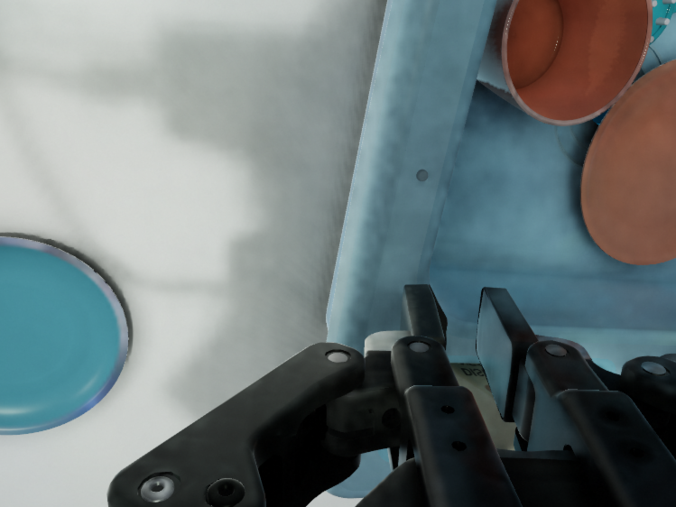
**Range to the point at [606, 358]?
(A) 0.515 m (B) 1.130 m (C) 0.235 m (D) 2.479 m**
C

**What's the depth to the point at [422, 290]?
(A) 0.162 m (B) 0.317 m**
A

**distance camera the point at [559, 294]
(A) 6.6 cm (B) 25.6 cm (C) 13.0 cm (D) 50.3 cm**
B

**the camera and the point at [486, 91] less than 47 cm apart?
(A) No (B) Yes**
B

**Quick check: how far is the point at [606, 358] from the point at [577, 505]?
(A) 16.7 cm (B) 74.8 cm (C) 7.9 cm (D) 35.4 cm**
A

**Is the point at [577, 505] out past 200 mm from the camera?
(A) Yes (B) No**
B

